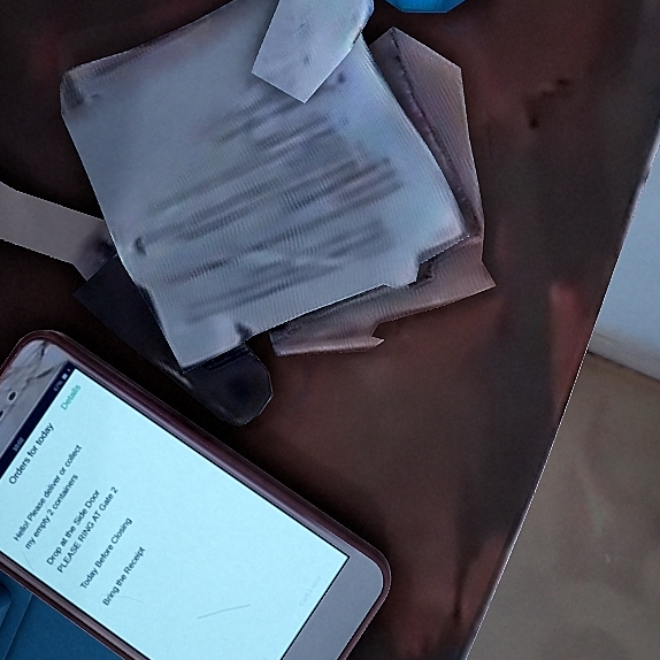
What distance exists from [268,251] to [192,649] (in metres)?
0.136

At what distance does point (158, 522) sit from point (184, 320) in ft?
0.226

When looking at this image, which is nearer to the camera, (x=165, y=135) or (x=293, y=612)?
(x=293, y=612)

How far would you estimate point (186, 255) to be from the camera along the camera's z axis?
0.900 feet

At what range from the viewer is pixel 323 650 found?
0.262m

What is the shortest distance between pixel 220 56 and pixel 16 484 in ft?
0.545

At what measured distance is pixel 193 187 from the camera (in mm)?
281

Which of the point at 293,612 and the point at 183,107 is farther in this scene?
the point at 183,107

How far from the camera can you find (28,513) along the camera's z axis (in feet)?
0.886

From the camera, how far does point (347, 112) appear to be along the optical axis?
0.279 m

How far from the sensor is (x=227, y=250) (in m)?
0.275

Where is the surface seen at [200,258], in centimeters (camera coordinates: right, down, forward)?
(-4.5, -2.5, 27.4)

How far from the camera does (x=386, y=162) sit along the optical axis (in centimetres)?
27.8

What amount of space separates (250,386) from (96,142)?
0.105 metres

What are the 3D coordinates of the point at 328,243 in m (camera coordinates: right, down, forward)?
(-0.001, -0.030, 0.275)

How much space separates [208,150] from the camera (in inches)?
11.16
